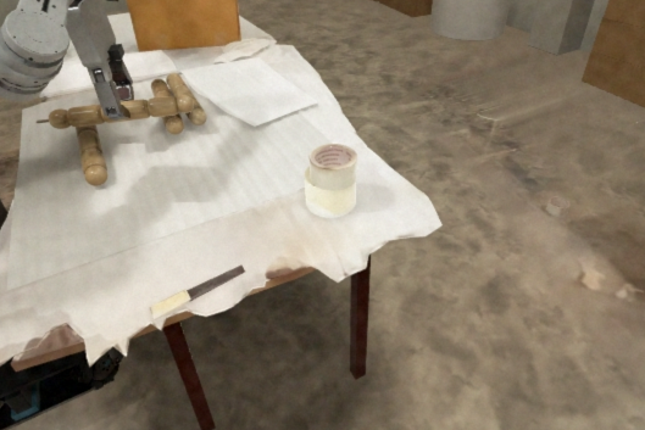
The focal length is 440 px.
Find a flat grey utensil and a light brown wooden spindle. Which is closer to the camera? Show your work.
Flat grey utensil: at (209, 286), depth ≈ 72.9 cm
Light brown wooden spindle: at (94, 112), depth ≈ 103.2 cm
Compare the depths: 72.9 < 103.2
Closer to the camera: flat grey utensil
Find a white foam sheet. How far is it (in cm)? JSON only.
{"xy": [257, 104], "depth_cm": 127.3}
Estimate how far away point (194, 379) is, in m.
1.060
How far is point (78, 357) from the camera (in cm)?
109.7
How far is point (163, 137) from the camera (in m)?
1.140
